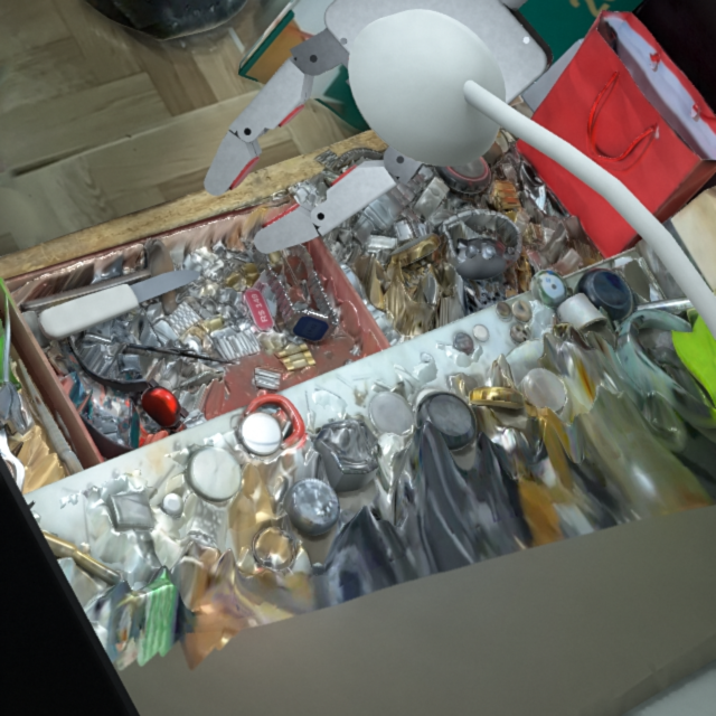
- What's the depth to the silver watch band located at column 299, row 326?
(A) 1.8m
(B) 1.3m
(C) 2.5m
(D) 3.6m
- (A) 1.8m
- In this picture, how far from the camera is the translucent whitish disc located at column 544, row 389?
(A) 4.8m
(B) 2.9m
(C) 1.8m
(D) 1.1m
- (C) 1.8m
- Where along the depth axis is the white handled knife located at column 67, row 320, counting from the camera?
(A) 3.5m
(B) 1.7m
- (B) 1.7m
